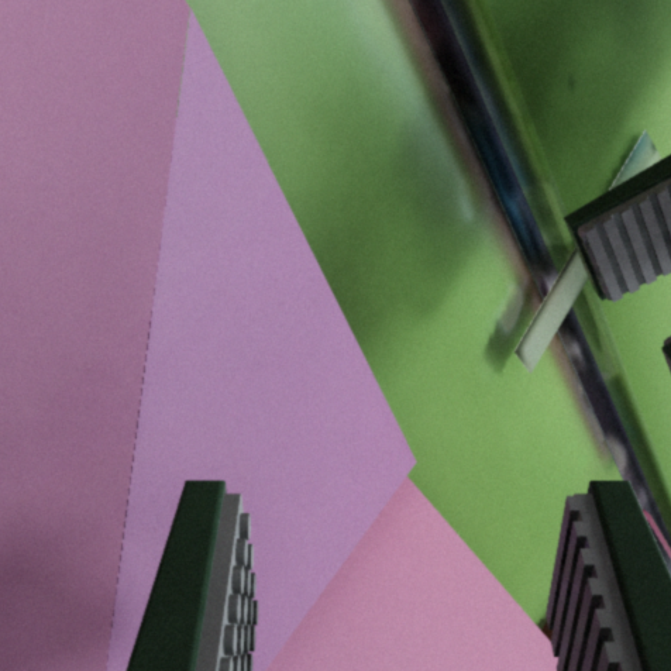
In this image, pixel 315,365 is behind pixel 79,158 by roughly 3.5 cm.
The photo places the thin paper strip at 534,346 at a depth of 25.7 cm.
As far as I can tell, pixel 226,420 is 15.9 cm from the camera.
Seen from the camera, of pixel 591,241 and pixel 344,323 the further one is pixel 591,241.
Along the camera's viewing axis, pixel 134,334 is 14.3 cm out.
